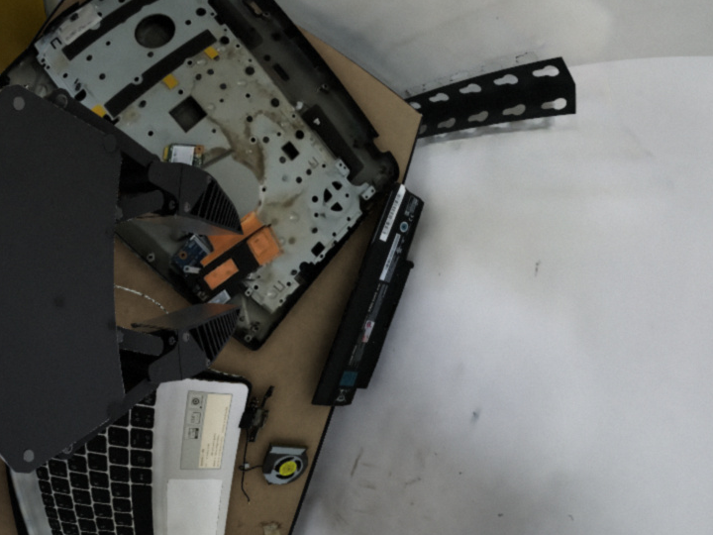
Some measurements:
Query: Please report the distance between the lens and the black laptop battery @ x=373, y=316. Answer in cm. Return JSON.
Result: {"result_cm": 28.7}
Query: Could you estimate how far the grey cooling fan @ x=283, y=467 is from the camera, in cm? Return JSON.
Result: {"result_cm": 26.4}
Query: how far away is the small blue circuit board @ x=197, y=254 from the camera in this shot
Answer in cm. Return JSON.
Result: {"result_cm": 20.6}
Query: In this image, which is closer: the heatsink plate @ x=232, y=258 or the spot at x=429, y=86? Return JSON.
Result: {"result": "heatsink plate @ x=232, y=258"}
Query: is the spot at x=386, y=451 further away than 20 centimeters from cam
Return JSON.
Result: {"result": true}
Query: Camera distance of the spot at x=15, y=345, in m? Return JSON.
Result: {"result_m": 0.038}
